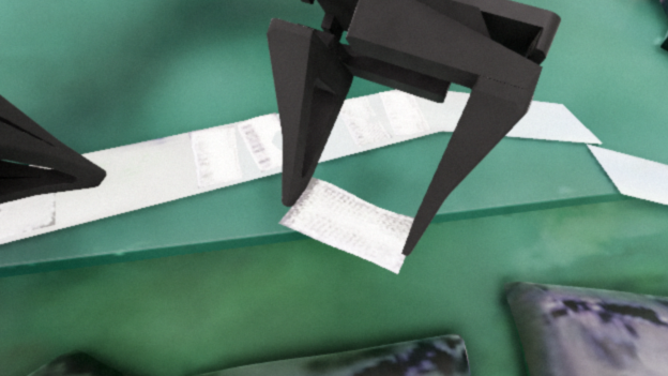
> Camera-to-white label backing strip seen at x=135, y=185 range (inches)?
10.7 inches or so.
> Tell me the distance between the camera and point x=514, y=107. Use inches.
Point x=514, y=107 sits about 4.7 inches away.
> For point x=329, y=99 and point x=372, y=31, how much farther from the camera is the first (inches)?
Roughly 2.3 inches.
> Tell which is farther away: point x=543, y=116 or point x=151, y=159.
I think point x=543, y=116.
